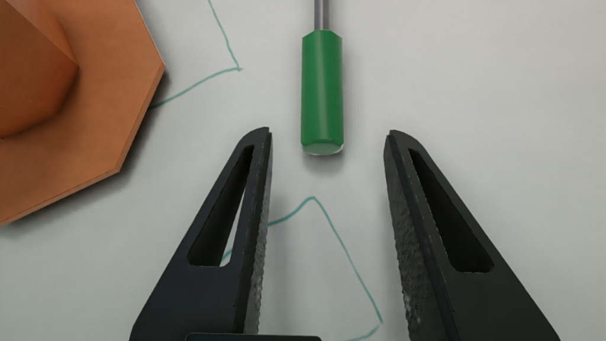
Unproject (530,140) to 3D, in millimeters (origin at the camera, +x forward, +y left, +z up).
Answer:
(153, -86, 11)

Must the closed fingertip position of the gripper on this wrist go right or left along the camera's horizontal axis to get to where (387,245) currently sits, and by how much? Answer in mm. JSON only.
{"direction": "right", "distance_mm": 22}

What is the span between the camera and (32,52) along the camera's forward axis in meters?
0.13

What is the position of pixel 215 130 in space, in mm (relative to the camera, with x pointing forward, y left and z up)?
(154, 33, 15)

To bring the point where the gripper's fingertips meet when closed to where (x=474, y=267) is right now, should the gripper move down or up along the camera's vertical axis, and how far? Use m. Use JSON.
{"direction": "down", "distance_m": 0.028}

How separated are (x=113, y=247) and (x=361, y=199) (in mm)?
90

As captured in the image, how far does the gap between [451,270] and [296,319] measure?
7.5 cm

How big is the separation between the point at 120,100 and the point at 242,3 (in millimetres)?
64

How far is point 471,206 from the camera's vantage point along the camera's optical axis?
14.7 centimetres

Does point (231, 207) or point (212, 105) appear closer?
point (231, 207)

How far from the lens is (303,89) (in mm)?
144

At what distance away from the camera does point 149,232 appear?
0.14m

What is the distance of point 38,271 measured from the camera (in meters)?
0.14

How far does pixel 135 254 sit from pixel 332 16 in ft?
0.39

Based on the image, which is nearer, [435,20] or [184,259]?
[184,259]

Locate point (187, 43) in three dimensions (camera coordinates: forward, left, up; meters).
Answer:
(0.163, 0.047, 0.051)

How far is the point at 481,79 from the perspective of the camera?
6.26 inches

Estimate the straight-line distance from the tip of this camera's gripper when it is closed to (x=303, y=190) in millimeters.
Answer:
29

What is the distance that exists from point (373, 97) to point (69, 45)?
11.5 cm

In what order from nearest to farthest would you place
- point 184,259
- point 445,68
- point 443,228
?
point 184,259 < point 443,228 < point 445,68

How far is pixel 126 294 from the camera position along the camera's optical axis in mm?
140

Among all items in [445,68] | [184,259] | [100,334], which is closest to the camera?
[184,259]

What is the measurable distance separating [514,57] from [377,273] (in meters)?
0.10

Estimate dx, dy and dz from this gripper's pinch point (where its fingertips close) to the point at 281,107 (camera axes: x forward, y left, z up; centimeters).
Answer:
(3.2, 1.6, 1.7)

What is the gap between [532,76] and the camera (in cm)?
15.9

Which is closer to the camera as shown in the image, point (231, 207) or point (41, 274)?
point (231, 207)

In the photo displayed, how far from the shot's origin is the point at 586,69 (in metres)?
0.16
